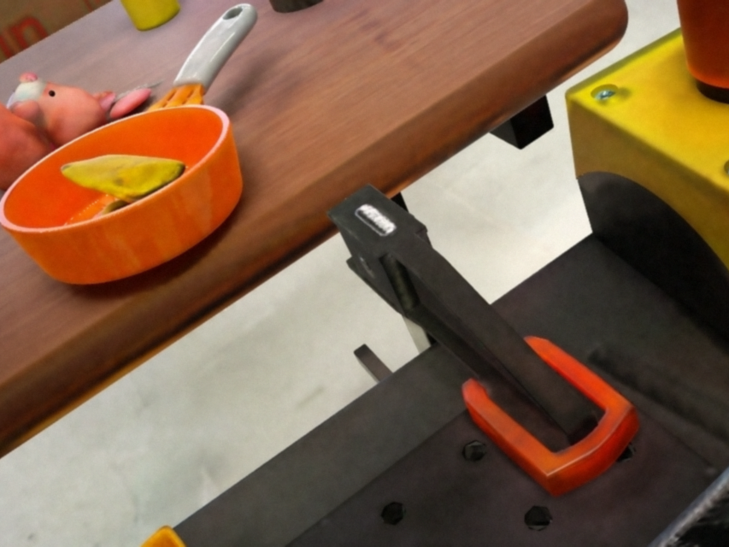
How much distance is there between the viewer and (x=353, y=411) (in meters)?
0.246

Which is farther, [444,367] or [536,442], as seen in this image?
[444,367]

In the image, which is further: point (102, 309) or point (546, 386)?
point (102, 309)

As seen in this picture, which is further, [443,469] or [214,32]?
[214,32]

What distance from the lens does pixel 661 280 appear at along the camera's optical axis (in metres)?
0.233

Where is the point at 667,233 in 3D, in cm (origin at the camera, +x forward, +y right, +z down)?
(21.4, 7.9, -1.0)

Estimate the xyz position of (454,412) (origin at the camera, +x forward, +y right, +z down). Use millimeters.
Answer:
(232, 25, 39)

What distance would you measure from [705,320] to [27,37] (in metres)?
0.520

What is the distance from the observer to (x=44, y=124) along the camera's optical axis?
385 mm

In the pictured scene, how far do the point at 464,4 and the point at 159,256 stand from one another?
0.603ft

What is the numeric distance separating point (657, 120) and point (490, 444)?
3.60 inches

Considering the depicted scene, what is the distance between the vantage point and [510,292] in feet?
0.848

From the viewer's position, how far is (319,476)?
0.233 m

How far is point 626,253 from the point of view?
24.6 cm

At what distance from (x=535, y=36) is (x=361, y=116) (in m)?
0.076

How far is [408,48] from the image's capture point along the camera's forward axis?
14.13 inches

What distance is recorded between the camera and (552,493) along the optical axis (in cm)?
18.8
